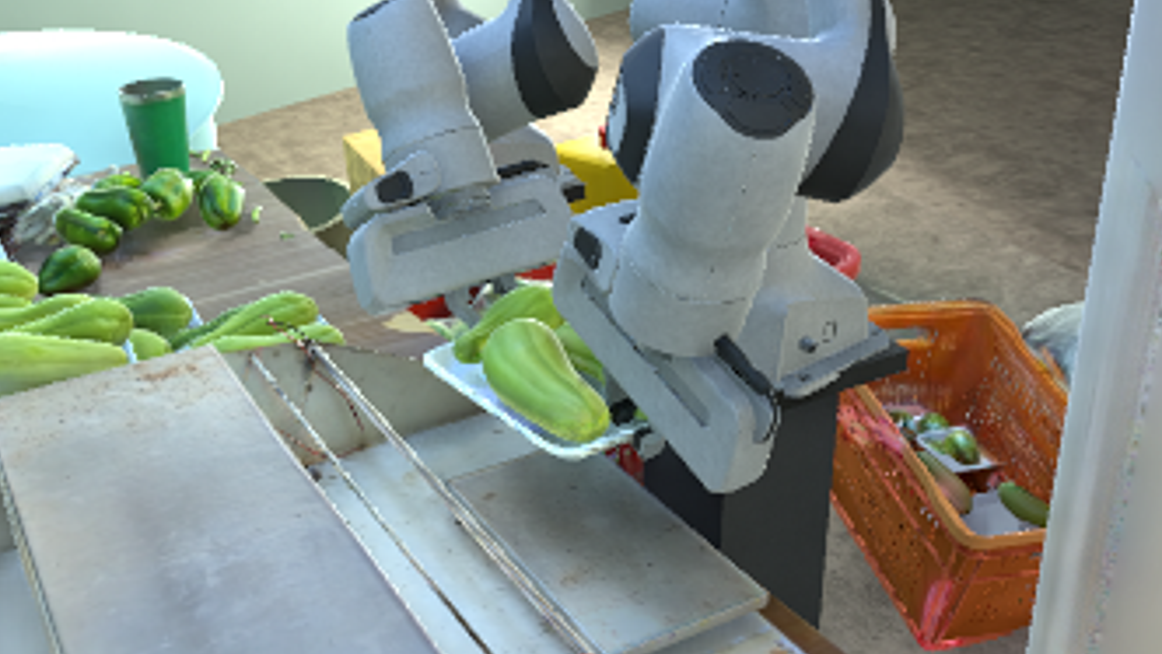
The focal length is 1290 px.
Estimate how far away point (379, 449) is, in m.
1.207
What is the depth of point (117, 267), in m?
1.654
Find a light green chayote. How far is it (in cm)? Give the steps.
Position in the image: (509, 358)
Edge pixels: (512, 408), (570, 367)
Size in the image = √((570 − 512)² + (408 − 367)²) = 71 px
True size ≈ 5.1 cm
Distance from the camera = focal length × true size / size in the image = 1290 × 5.1 / 71 = 92.7 cm
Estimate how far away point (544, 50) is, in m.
1.069
